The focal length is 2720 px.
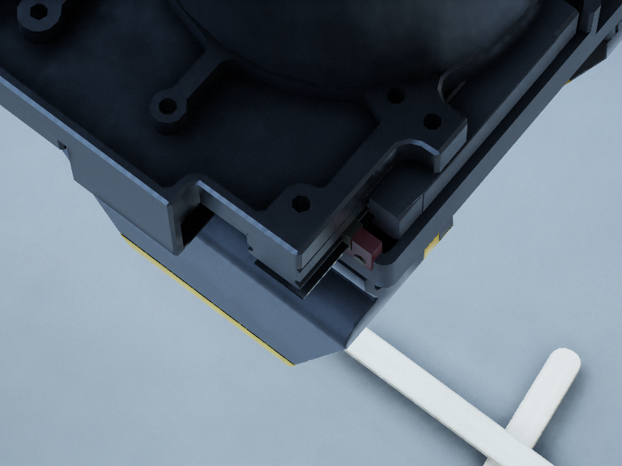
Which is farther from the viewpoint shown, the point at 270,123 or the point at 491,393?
the point at 491,393

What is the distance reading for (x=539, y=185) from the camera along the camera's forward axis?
55.4 cm

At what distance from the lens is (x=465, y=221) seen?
0.551 metres

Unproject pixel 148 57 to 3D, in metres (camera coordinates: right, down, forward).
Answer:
(-0.022, -0.024, 0.367)

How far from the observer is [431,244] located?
395 mm

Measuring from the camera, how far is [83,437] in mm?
535

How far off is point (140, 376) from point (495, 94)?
18.8 cm

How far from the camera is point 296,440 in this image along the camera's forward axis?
1.751ft

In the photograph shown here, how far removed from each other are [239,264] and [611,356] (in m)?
0.162

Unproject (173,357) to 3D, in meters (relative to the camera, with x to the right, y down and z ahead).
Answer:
(-0.027, 0.025, 0.541)

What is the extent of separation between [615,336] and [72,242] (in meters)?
0.111

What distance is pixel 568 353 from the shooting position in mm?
537

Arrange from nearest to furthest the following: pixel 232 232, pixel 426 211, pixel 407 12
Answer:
pixel 407 12 → pixel 426 211 → pixel 232 232

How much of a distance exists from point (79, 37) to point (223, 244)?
1.69 inches

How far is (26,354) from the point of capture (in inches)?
21.33

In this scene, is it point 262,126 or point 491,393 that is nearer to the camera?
point 262,126

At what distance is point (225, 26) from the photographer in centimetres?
35.7
